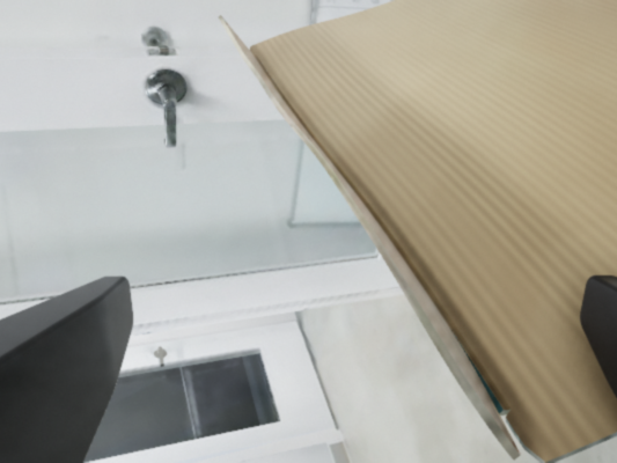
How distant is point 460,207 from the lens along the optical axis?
0.501 feet

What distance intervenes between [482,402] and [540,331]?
0.115ft

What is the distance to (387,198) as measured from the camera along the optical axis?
6.41 inches

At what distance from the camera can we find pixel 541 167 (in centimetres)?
15.8

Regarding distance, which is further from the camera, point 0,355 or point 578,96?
point 578,96

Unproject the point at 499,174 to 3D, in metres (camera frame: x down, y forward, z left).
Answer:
(-0.016, 0.160, -0.053)

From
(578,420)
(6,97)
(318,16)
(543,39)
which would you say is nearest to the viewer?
(578,420)

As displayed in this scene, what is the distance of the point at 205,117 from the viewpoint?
1314mm

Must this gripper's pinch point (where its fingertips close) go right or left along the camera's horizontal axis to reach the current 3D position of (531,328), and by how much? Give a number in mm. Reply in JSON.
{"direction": "right", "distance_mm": 37}

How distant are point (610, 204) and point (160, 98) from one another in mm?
1190

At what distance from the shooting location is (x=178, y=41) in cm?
140.8

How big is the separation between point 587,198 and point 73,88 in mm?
1201

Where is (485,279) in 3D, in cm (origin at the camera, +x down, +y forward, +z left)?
(1.1, 13.2, -4.1)

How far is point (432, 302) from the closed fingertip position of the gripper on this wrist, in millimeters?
25

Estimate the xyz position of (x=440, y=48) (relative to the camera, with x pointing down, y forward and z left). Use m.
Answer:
(-0.073, 0.228, -0.053)

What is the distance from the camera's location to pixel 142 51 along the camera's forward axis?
46.64 inches

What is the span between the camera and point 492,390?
0.110m

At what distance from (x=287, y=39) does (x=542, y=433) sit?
21.8 centimetres

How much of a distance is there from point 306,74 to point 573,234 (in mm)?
137

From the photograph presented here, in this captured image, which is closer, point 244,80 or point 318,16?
point 244,80

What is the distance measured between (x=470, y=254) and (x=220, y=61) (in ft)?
3.821

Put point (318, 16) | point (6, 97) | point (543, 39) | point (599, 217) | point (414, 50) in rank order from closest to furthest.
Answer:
point (599, 217)
point (543, 39)
point (414, 50)
point (6, 97)
point (318, 16)

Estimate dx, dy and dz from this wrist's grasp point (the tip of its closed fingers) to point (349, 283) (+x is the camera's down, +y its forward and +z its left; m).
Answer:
(0.162, 1.850, -0.129)

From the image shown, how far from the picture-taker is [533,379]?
0.111m

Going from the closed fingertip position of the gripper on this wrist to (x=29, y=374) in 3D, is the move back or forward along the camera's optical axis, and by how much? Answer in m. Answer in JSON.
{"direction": "back", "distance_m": 0.036}

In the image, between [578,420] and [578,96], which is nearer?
[578,420]

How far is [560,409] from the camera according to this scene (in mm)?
105
